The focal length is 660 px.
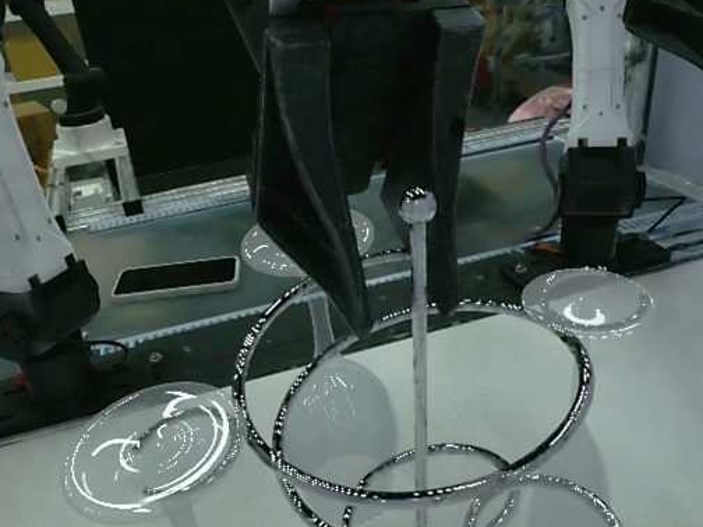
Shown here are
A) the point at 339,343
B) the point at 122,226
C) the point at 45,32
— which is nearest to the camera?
the point at 339,343

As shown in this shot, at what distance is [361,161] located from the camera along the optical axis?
0.31m

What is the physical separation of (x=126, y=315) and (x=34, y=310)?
25.1 cm

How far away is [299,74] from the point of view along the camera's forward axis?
240 mm

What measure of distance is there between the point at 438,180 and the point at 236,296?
0.57 metres

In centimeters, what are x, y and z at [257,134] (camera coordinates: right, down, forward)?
(-4.0, -5.4, 27.6)

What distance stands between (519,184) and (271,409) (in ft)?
2.05

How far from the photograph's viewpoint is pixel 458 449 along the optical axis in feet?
1.15

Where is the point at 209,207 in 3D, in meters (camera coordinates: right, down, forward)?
(-0.233, -0.093, 1.079)

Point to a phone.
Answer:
[156, 280]

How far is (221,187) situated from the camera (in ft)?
3.83

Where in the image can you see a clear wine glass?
(175,430)

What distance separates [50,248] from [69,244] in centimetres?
2.0

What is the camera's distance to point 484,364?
66.1 cm

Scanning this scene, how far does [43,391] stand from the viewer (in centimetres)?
61.4

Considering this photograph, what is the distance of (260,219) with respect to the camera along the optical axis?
0.31 metres

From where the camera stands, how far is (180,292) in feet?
2.71

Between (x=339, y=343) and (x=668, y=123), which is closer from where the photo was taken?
(x=339, y=343)

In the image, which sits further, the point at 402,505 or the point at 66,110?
the point at 66,110
